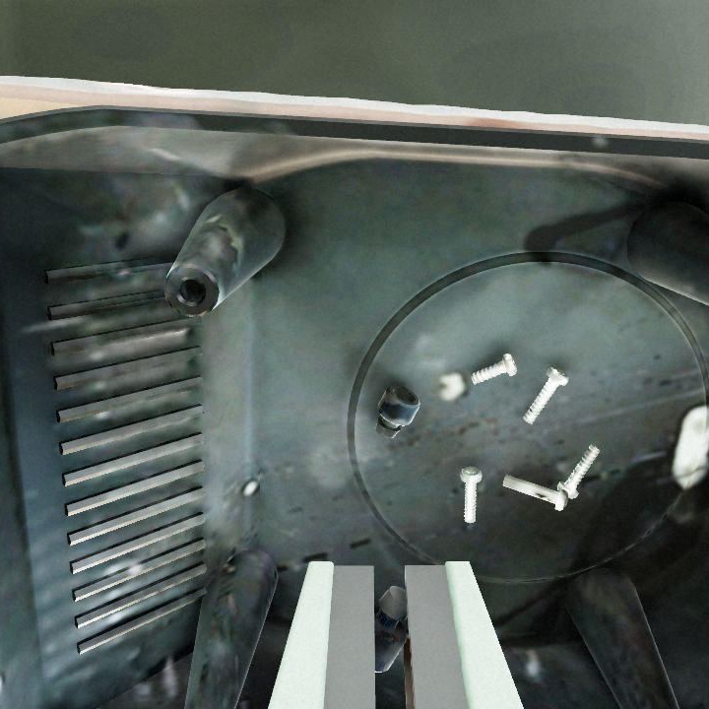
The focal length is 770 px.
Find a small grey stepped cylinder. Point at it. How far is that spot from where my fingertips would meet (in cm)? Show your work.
Where the fingertips would meet: pixel (389, 620), depth ≈ 14.5 cm
Small grey stepped cylinder: pixel (397, 408), depth ≈ 17.6 cm
Forward = object depth − fingertip depth = 17.6 − 14.5 = 3.1 cm
Right of the fingertips ≈ 0.3 cm
Down from the fingertips ≈ -3.8 cm
Total distance = √(forward² + right² + down²) = √(3.1² + 0.3² + (-3.8)²) = 4.9 cm
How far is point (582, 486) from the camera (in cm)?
19.2
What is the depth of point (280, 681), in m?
0.114
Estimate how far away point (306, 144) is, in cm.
15.4
